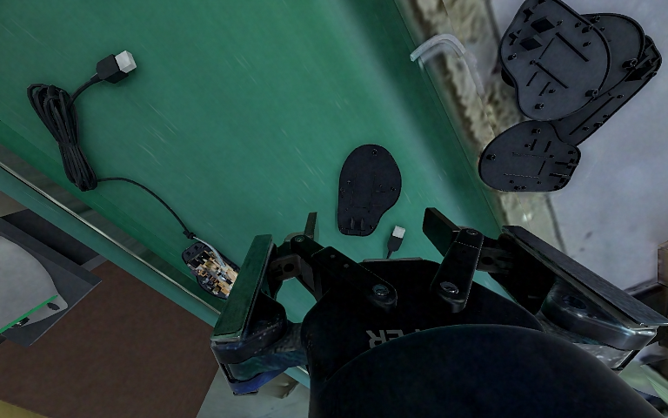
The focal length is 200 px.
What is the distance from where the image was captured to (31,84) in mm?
177

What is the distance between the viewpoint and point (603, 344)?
6.4 centimetres

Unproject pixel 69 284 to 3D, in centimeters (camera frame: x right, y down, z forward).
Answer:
(-36.7, 10.4, 27.3)

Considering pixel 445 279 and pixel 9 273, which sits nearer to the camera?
pixel 445 279

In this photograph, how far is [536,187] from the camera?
0.22 metres

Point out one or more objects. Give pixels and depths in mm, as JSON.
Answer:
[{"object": "curved strip", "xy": [460, 50], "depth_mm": 161}]

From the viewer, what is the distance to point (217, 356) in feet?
0.20

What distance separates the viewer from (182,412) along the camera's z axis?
1.689ft

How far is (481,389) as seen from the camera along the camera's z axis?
0.03 m

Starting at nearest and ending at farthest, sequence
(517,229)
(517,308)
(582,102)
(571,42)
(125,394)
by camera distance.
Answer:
(517,308) < (517,229) < (571,42) < (582,102) < (125,394)

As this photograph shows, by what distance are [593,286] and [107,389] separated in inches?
28.52

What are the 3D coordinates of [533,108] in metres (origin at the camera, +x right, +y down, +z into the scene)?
(0.183, -0.092, 0.180)

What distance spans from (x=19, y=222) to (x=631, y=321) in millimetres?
603

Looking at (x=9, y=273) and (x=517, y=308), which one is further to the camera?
(x=9, y=273)

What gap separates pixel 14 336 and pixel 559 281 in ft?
2.22

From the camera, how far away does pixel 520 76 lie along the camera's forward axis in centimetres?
16.9

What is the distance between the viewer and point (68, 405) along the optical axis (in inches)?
13.95

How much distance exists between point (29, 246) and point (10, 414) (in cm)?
34.1
